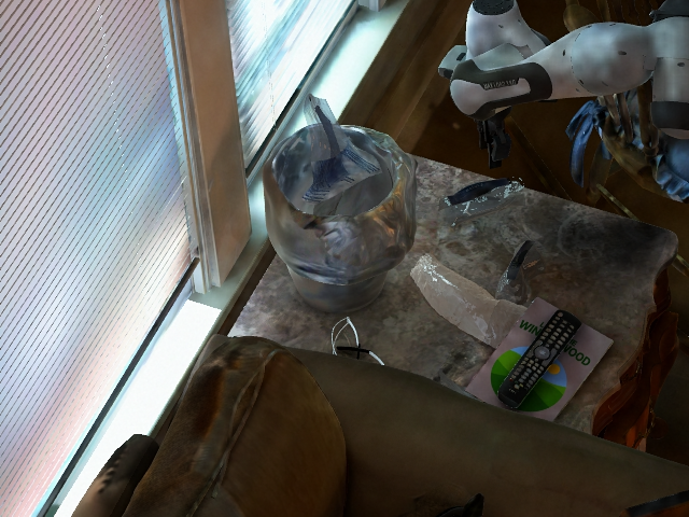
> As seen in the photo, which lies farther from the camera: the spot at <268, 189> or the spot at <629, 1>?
The spot at <629, 1>.
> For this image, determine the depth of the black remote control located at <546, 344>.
About 13.0ft.
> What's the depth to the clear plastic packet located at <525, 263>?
About 13.4ft.
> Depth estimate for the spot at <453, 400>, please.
About 12.4ft.
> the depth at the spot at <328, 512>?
About 11.9ft.
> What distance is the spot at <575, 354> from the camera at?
About 13.0ft.
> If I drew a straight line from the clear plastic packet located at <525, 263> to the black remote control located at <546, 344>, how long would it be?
About 0.6ft.
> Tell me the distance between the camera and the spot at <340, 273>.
About 12.7ft.
